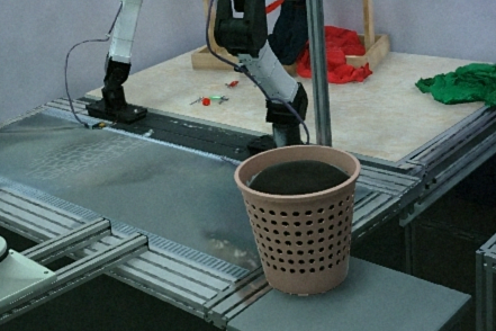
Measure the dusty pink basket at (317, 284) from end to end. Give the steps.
Real span ≈ 25.4 cm
Edges: (297, 145), (297, 294)
Span in the image = 294 - 145 = 149 px
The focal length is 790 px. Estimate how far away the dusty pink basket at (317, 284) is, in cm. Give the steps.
Distance from the camera = focal length × real span / span in the image = 790 × 25.4 / 149 = 134.7 cm
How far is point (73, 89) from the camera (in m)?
2.50
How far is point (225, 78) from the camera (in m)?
2.43
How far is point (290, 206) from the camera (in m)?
1.20
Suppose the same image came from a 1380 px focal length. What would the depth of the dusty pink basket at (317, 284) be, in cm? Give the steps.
Distance from the camera = focal length × real span / span in the image = 1380 × 25.4 / 149 = 235.2 cm
